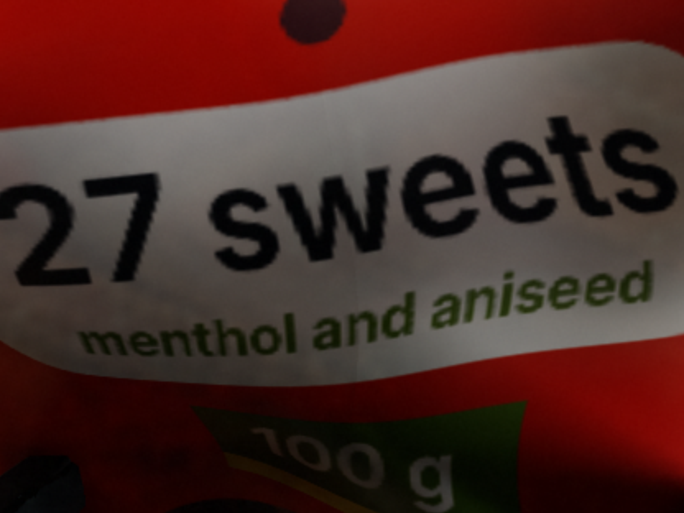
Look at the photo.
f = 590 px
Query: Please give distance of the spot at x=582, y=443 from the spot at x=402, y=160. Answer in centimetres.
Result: 3.3cm
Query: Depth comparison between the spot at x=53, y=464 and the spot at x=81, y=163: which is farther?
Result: The spot at x=53, y=464
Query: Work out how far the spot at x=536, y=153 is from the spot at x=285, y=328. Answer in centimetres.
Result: 3.0cm
